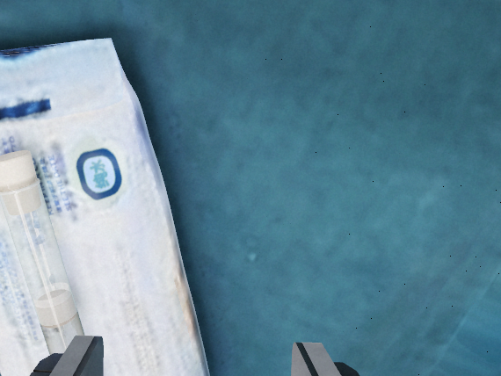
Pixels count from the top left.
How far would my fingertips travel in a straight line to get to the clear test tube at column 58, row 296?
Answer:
15 cm
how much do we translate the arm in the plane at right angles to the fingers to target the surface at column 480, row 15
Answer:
right 15 cm, up 13 cm
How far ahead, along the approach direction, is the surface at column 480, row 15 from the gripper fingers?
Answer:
18 cm
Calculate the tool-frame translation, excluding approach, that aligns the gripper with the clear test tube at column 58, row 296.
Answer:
left 7 cm, down 2 cm
